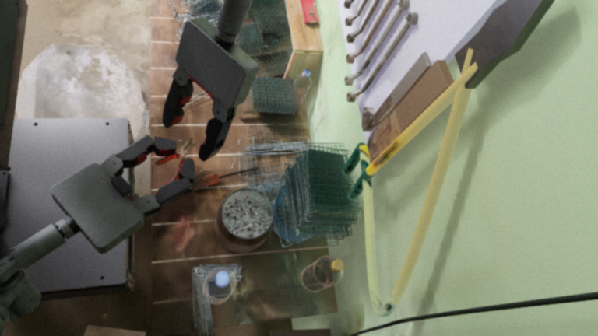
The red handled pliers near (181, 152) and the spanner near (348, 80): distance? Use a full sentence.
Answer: The direct distance between the red handled pliers near (181, 152) and the spanner near (348, 80) works out to 18.1 inches.
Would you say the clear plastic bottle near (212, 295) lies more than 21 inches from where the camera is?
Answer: Yes
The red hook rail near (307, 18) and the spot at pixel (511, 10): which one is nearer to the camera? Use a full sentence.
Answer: Comparing how far the red hook rail near (307, 18) and the spot at pixel (511, 10) are from the camera, the nearer is the spot at pixel (511, 10).
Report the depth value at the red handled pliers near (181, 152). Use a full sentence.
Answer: The red handled pliers near (181, 152) is at a depth of 41.6 inches.
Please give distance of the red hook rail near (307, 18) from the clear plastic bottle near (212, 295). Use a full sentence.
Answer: The red hook rail near (307, 18) and the clear plastic bottle near (212, 295) are 30.2 inches apart.
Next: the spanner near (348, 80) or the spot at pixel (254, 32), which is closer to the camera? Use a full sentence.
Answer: Looking at the spanner near (348, 80) and the spot at pixel (254, 32), the camera sits closer to the spanner near (348, 80).
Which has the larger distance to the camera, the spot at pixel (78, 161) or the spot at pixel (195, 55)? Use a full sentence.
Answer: Between the spot at pixel (78, 161) and the spot at pixel (195, 55), the more distant from the lens is the spot at pixel (78, 161).
